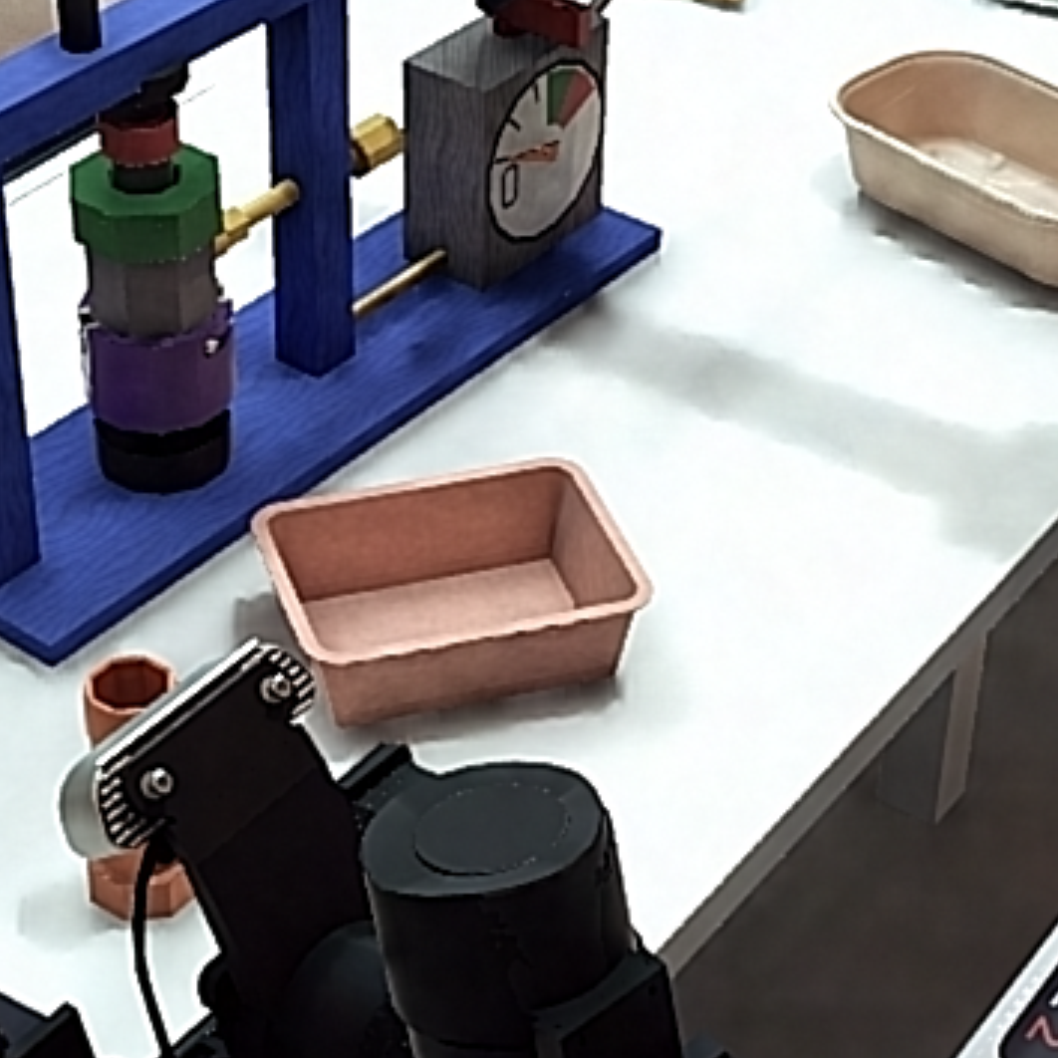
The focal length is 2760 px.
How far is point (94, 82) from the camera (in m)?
1.060
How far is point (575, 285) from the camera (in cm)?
131.7
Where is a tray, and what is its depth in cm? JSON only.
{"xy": [443, 617], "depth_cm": 113.1}
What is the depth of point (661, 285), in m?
1.343
